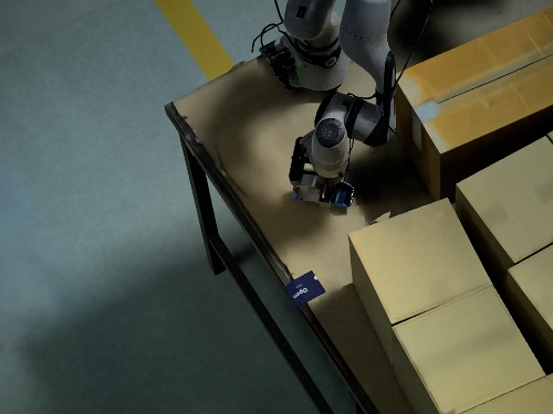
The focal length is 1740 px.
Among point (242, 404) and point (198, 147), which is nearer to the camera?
point (198, 147)

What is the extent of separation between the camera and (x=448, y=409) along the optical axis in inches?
152.44

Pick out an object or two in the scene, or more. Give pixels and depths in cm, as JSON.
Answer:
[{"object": "brown carton", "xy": [385, 259], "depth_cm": 408.0}]

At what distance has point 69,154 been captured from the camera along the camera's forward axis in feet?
18.61

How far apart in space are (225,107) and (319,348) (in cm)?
98.1

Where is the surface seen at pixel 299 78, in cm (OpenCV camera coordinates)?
(5.9, -33.6, 455.9)

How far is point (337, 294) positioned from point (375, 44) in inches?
26.51

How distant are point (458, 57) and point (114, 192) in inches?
64.57

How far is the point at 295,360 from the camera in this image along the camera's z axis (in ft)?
16.29

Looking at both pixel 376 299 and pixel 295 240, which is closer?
pixel 376 299

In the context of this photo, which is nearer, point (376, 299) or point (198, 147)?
point (376, 299)

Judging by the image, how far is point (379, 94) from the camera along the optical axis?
4087mm

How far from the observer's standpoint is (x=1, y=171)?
18.574 feet

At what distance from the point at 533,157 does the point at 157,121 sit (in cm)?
183.3

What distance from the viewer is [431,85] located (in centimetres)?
427.2

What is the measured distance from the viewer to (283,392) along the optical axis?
5198 millimetres

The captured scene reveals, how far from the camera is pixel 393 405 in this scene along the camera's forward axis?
4.16 meters

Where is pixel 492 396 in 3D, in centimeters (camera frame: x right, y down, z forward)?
(48.2, 42.4, 387.9)
